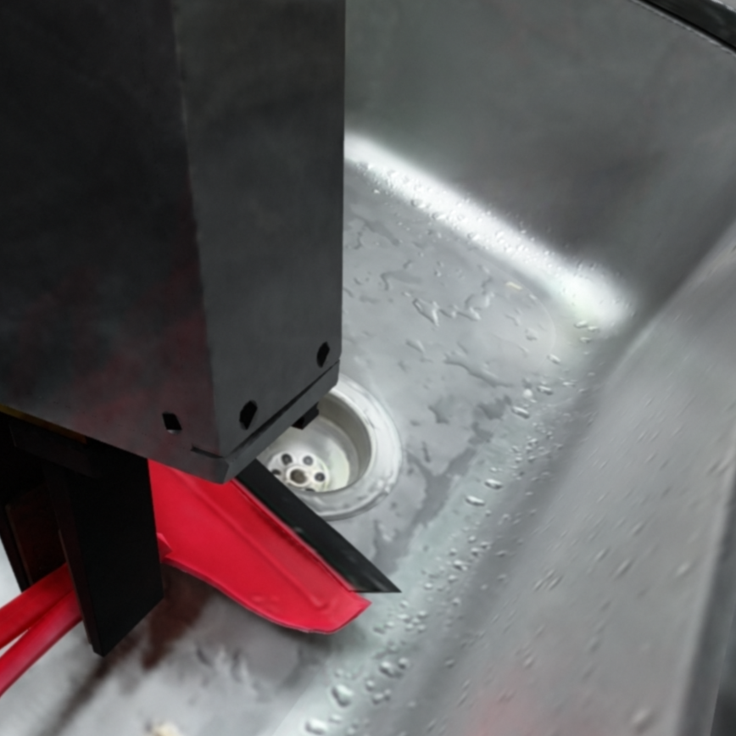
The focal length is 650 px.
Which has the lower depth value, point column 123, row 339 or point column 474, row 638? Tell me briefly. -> The closer one is point column 123, row 339.
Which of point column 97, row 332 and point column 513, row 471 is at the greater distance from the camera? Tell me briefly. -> Point column 513, row 471 lies farther out.
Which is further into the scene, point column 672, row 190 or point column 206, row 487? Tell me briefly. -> Point column 672, row 190 is further away.
